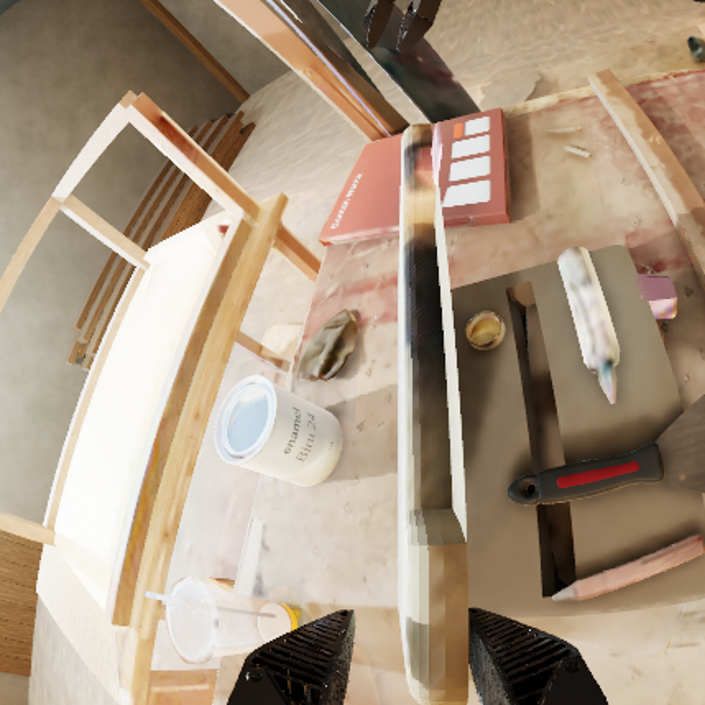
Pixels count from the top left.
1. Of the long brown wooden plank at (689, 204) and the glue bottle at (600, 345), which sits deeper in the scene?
the long brown wooden plank
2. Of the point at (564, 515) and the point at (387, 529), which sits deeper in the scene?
the point at (387, 529)
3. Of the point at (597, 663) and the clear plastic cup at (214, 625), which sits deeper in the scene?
the clear plastic cup at (214, 625)
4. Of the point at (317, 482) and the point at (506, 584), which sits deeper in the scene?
the point at (317, 482)
